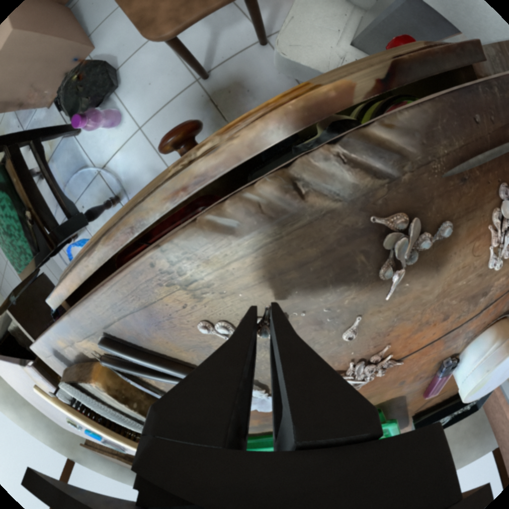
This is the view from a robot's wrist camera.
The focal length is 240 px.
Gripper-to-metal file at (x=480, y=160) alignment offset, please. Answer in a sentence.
You point straight at the metal file at (x=480, y=160) after moving 11.8cm to the right and 8.7cm up.
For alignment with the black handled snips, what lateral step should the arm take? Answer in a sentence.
The sideways correction needed to align the end effector with the black handled snips is 7.8cm to the left.
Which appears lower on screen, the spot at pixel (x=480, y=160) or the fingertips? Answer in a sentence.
In the photo, the fingertips appear lower than the spot at pixel (x=480, y=160).
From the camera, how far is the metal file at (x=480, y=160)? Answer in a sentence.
The distance between the camera and the metal file at (x=480, y=160) comes out to 7.9cm.
